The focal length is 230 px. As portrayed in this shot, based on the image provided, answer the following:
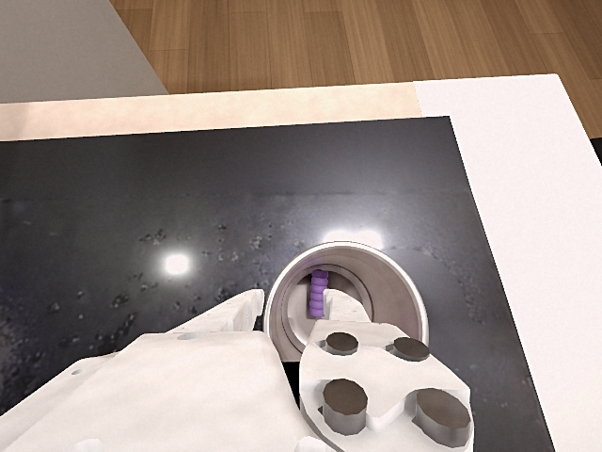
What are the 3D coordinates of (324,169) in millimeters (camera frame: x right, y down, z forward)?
(26, -62, 257)

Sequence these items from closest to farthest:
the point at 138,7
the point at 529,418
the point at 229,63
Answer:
the point at 529,418
the point at 229,63
the point at 138,7

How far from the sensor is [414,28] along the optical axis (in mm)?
1336

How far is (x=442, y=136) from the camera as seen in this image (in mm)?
272

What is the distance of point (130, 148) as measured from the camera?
258 mm

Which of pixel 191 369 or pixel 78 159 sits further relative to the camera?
pixel 78 159

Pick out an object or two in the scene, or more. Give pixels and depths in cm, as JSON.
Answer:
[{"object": "purple pen grip", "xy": [317, 296], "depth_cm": 19.2}]

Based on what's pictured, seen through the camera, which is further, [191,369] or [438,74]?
[438,74]

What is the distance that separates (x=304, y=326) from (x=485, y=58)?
1.799 m

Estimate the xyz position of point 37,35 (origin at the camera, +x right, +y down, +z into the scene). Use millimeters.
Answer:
(-464, -335, 410)

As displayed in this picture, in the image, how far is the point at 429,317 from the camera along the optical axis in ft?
0.716

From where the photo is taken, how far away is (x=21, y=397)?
0.193 meters

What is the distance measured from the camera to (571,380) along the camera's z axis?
207 millimetres

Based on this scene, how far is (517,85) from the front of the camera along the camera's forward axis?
0.970 ft

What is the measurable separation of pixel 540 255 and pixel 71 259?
464 mm

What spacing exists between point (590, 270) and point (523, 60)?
5.610 feet

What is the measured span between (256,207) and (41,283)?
21.0 cm

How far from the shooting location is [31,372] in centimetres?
19.9
